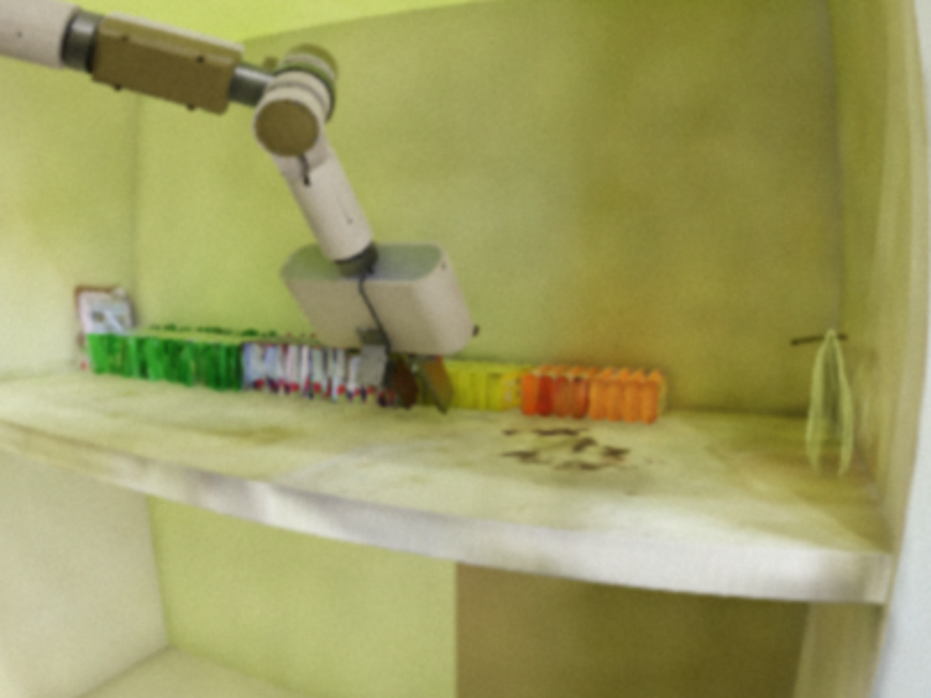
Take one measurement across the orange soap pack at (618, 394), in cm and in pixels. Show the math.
Real size ≈ 7.0 cm
Opposite edges: (590, 393), (665, 397)
Size in the image = sqrt((665 - 590)^2 + (397 - 393)^2) = 75 px
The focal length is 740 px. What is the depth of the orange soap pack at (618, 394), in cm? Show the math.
Depth = focal length * real size / size in the image = 740 * 7.0 / 75 = 69.1 cm
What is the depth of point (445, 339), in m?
0.583
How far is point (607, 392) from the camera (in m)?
0.655
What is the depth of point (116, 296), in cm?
93.6
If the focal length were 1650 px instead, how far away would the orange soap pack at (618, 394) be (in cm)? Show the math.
Depth = focal length * real size / size in the image = 1650 * 7.0 / 75 = 154.0 cm
